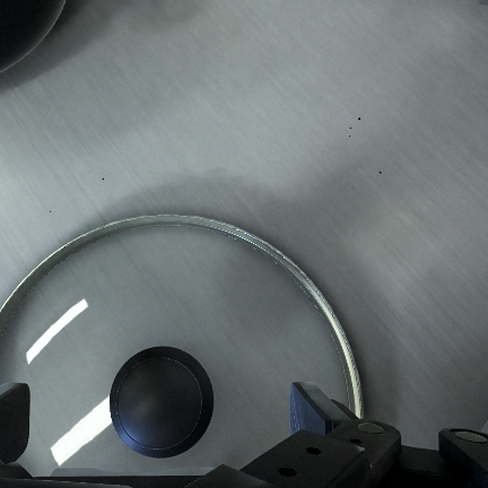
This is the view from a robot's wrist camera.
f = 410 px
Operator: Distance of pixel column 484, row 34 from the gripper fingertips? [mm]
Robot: 420
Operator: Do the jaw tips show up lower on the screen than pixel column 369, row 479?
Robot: no
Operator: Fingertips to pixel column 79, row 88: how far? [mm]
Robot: 281
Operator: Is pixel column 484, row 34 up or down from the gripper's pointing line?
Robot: up
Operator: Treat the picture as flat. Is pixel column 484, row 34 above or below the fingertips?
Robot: above
